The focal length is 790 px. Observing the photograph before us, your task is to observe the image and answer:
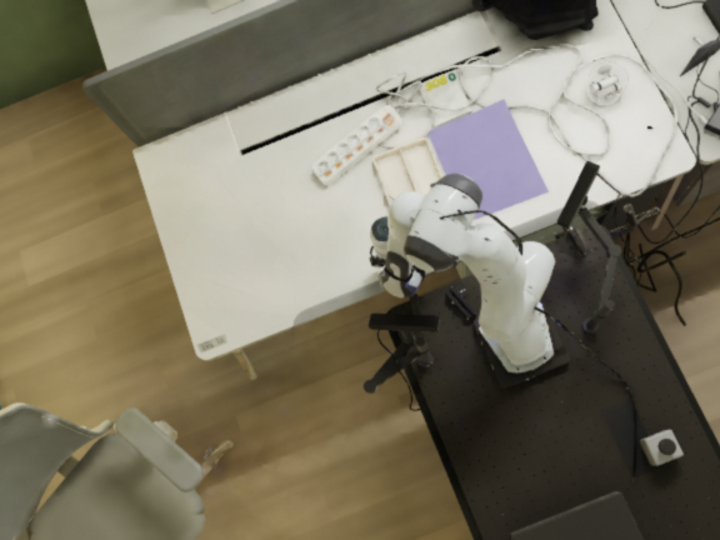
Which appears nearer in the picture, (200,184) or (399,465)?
(200,184)

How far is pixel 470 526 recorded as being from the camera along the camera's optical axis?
213.1 centimetres

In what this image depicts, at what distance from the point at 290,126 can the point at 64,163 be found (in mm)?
1379

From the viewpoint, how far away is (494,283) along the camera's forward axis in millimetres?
1721

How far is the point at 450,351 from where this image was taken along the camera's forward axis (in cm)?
224.0

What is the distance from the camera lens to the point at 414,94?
2.464m

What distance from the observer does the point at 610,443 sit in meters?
2.122

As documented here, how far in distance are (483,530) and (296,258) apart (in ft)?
3.099

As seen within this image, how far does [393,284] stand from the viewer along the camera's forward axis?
199.9cm

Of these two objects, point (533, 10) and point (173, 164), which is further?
point (173, 164)

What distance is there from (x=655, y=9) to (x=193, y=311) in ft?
5.607

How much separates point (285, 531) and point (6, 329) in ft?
4.679

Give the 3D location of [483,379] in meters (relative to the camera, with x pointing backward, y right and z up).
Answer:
(-2.209, 0.344, -0.306)

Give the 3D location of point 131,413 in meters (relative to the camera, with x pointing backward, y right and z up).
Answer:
(-2.365, -0.689, -0.432)

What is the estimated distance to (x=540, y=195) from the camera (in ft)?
7.732

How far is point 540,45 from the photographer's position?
247.8 centimetres

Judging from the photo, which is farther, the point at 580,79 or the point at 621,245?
the point at 621,245
